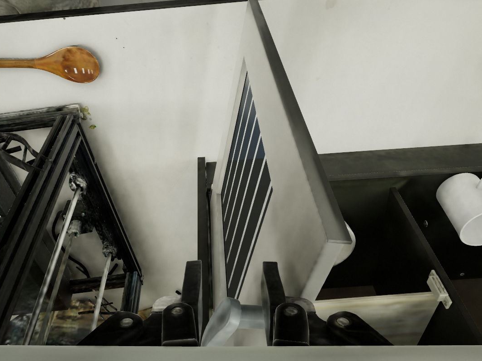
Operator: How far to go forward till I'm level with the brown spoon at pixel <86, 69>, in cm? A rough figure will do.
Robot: about 38 centimetres
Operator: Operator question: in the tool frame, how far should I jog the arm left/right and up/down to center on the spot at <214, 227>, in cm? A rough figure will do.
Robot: left: 2 centimetres, down: 11 centimetres
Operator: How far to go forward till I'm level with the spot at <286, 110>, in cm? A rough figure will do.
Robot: about 6 centimetres
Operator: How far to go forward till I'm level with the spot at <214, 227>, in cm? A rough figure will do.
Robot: about 29 centimetres
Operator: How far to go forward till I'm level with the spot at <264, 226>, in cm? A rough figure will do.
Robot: about 6 centimetres
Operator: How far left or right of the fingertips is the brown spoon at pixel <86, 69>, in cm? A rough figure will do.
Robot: left: 19 centimetres
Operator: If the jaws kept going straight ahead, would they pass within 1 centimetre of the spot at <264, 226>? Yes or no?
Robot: no
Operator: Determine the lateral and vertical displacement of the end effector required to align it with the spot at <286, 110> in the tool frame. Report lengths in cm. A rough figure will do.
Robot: right: 3 centimetres, up: 7 centimetres
